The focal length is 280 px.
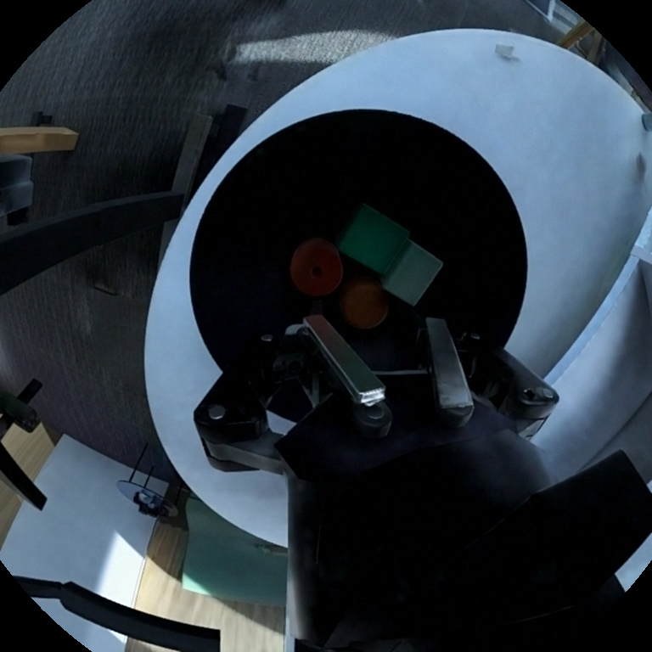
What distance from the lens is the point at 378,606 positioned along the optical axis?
2.6 centimetres

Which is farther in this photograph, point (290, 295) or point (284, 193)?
point (290, 295)

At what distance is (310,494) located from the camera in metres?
0.05

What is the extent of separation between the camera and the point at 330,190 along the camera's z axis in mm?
152

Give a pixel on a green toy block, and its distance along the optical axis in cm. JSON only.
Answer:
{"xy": [362, 237], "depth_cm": 14.6}

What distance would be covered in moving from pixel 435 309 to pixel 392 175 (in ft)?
0.31

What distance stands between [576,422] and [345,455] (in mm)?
259

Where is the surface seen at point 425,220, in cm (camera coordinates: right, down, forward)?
(6.3, -6.7, 15.9)

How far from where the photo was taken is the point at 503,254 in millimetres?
127

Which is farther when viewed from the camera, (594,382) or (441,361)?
(594,382)

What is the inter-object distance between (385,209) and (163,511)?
1.88 meters

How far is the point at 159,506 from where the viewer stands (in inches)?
49.67

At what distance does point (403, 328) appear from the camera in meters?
0.16

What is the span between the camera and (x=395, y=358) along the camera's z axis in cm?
19.3

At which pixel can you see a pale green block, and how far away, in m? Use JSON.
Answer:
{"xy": [411, 283], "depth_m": 0.146}

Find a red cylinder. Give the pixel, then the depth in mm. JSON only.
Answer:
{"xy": [325, 269], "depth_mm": 151}

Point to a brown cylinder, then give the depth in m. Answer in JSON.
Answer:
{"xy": [362, 308], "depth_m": 0.168}

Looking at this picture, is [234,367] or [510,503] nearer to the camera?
[510,503]

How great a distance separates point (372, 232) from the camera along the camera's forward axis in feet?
0.47

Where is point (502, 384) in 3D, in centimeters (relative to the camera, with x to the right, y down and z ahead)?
(8.4, 2.8, 11.2)

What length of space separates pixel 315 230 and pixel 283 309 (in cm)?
5.7
